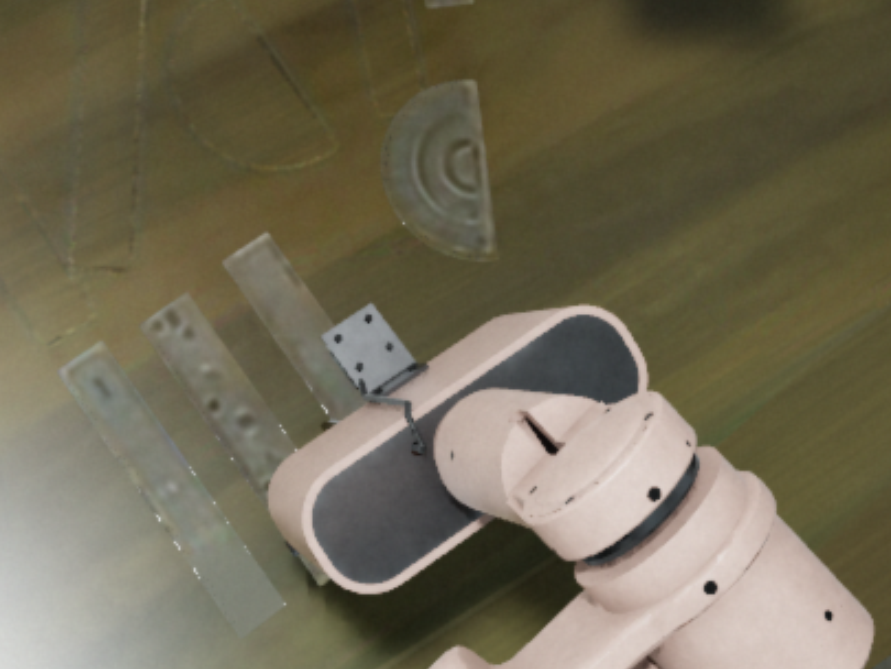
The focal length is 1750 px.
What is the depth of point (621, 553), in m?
0.523
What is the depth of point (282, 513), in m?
0.707
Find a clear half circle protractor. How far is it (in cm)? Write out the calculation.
Pixel: (454, 170)
Edges: (424, 90), (444, 255)
Apparent size = √((444 − 424)² + (255 − 90)²) = 166 px
True size ≈ 9.4 cm
Distance = focal length × true size ÷ apparent size = 1750 × 9.4 ÷ 166 = 99.1 cm
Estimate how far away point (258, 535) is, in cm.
86.3
